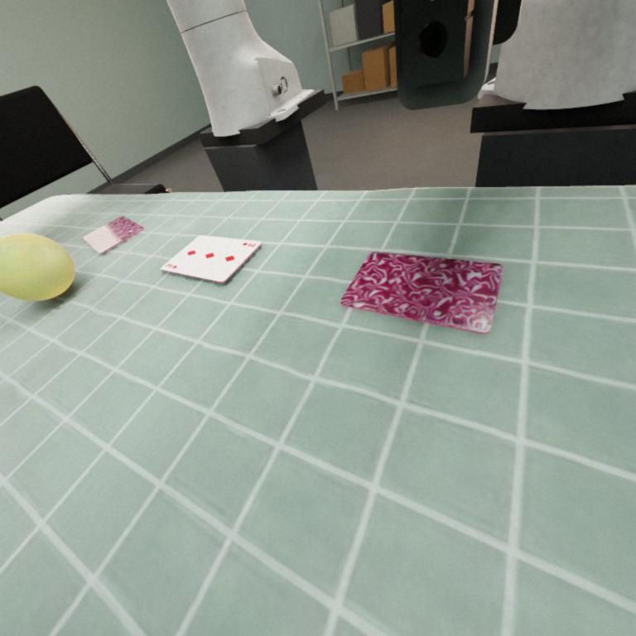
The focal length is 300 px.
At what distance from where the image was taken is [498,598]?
0.091 meters

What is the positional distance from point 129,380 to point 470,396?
20.2 cm

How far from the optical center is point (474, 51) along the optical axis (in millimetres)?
71

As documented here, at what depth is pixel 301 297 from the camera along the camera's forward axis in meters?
0.209

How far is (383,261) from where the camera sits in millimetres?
210

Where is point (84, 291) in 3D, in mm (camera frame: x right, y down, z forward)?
(-232, -27, 297)

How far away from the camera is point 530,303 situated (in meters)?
0.159

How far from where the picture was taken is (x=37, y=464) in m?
0.168

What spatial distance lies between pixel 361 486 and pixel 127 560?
10.1 centimetres

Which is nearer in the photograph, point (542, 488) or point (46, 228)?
point (542, 488)

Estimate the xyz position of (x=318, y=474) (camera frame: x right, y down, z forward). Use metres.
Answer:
(0.000, 0.067, 0.127)

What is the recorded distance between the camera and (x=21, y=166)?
1209mm

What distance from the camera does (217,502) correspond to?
13.0 cm

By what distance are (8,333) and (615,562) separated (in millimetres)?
425

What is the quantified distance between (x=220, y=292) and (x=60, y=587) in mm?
177

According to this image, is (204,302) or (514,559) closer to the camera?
(514,559)

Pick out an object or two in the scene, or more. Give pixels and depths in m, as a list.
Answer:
- yellow ball (31, 275): 0.260 m
- pink playing card (113, 238): 0.365 m

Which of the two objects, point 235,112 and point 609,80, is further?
point 235,112
